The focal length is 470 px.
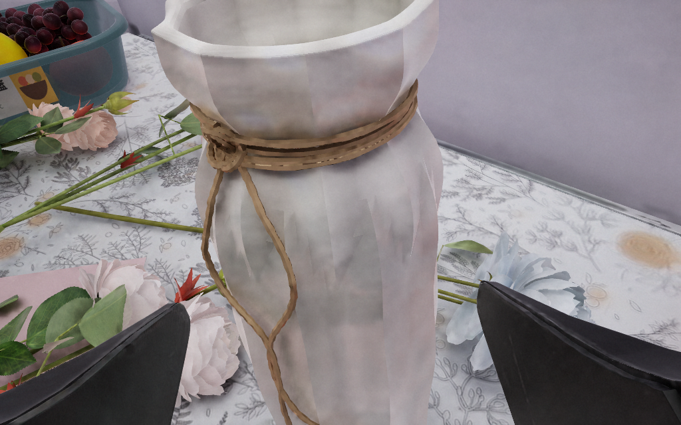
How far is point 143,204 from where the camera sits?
1.492 feet

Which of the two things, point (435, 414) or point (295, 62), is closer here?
point (295, 62)

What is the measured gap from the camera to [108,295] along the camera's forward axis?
29.6cm

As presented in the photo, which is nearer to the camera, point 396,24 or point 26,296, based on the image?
point 396,24

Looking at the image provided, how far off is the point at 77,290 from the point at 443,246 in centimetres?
26.5

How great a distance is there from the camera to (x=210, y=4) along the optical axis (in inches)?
5.13

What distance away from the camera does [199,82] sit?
4.00 inches

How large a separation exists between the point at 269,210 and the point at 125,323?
0.751ft

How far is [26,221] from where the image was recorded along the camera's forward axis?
0.450 m

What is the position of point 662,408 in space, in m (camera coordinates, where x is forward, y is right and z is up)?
(0.068, 0.047, -0.028)

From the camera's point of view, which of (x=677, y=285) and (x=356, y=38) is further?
(x=677, y=285)

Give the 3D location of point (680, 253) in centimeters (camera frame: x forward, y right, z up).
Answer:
(35.4, 25.6, -3.1)

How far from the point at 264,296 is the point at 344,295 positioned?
2.5 centimetres

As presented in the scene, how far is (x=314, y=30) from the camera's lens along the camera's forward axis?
0.146m

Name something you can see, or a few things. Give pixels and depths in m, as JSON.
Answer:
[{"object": "peach rose stem", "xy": [98, 131], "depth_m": 0.513}]

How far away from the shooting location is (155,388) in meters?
0.120

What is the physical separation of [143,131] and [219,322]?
14.04 inches

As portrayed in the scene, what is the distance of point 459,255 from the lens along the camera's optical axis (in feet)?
1.215
